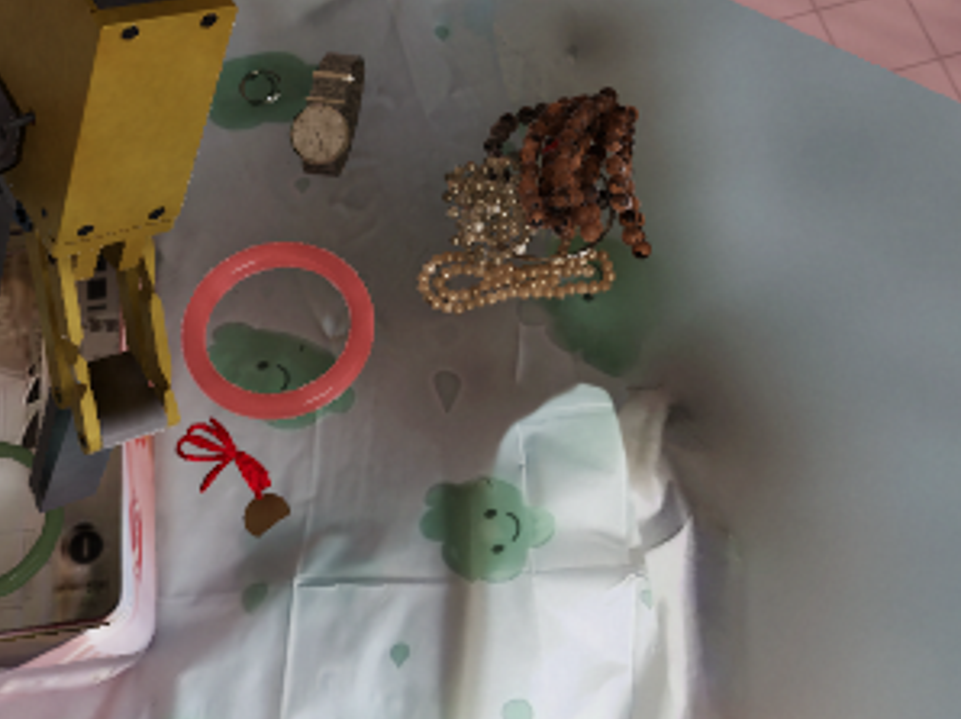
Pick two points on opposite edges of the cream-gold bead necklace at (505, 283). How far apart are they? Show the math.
Real span ~ 8.5 cm
Endpoints: (420, 283), (608, 283)
Span in pixels = 608 - 420 = 188 px
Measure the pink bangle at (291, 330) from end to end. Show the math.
Real span ~ 8.5 cm
Endpoints: (181, 330), (374, 330)
Span in pixels = 374 - 181 = 193 px
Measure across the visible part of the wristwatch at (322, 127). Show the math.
Real span ~ 5.8 cm
Endpoints: (311, 173), (341, 55)
Span in pixels = sqrt((341 - 311)**2 + (173 - 55)**2) = 122 px
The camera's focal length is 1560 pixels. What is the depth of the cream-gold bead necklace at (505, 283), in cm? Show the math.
Depth = focal length * real span / span in pixels = 1560 * 8.5 / 188 = 70.5 cm
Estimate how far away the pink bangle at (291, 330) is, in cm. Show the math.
Depth = focal length * real span / span in pixels = 1560 * 8.5 / 193 = 68.7 cm
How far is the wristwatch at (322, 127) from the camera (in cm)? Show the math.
Depth = focal length * real span / span in pixels = 1560 * 5.8 / 122 = 74.2 cm
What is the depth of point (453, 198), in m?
0.707
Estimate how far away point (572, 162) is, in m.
0.681
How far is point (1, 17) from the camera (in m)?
0.448
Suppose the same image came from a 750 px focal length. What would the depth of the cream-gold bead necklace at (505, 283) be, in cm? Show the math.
Depth = focal length * real span / span in pixels = 750 * 8.5 / 188 = 33.9 cm
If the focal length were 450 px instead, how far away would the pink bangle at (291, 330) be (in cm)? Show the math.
Depth = focal length * real span / span in pixels = 450 * 8.5 / 193 = 19.8 cm
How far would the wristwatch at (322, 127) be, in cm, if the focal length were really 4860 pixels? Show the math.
Depth = focal length * real span / span in pixels = 4860 * 5.8 / 122 = 231.0 cm
